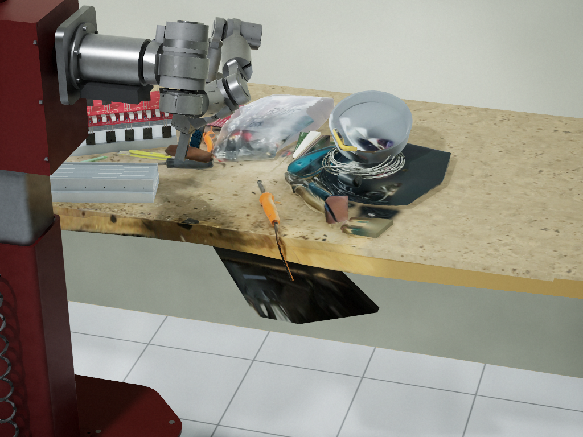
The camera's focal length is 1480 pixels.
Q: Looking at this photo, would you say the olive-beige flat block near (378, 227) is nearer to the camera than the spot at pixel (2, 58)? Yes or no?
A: No
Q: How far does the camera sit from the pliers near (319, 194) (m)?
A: 3.16
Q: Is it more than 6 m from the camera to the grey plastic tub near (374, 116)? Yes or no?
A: No
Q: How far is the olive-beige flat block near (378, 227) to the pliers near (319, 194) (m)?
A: 0.18
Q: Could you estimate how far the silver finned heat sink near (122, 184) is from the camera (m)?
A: 3.15
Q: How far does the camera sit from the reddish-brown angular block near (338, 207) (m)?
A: 3.08
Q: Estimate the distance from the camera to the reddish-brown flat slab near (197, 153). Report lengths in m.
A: 3.21
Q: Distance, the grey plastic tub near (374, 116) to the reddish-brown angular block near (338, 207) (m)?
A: 0.30
